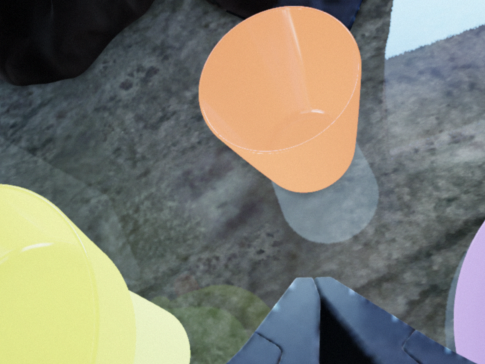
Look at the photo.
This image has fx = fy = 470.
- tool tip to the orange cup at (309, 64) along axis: 17.1cm.
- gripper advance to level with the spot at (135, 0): 29.0cm.
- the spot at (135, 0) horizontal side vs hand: Left.
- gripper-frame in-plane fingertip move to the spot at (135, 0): 10.7cm left, 9.4cm up.
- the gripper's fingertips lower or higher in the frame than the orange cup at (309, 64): Lower.
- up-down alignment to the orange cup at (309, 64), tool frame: 5.0cm up.
